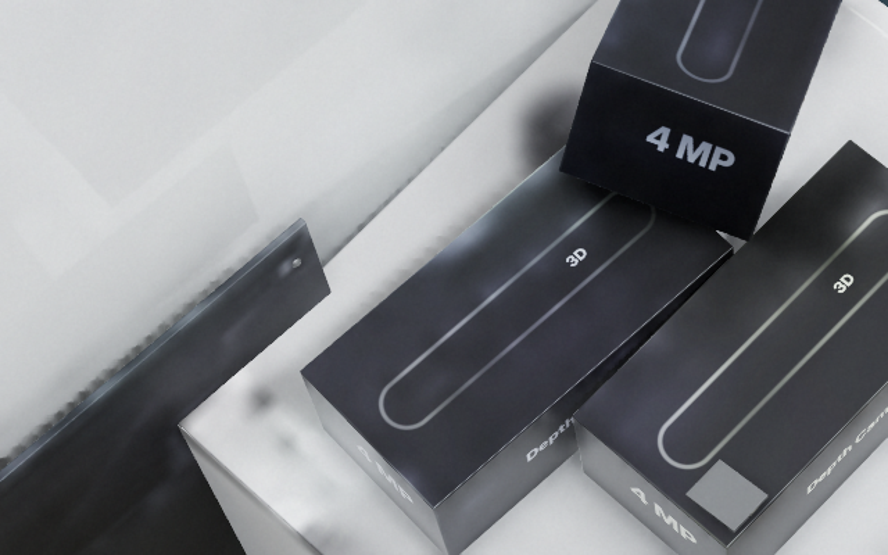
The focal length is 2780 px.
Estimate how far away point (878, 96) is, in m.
1.472
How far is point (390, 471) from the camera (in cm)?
134.3
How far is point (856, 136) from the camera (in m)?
1.463
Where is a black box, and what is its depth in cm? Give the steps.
Location: (691, 70)
Endpoints: (596, 47), (796, 121)
Apparent span = √((796 - 596)² + (121 - 47)²) = 213 px
True span ≈ 10.1 cm
Distance = focal length × true span / apparent span = 2780 × 10.1 / 213 = 131.8 cm
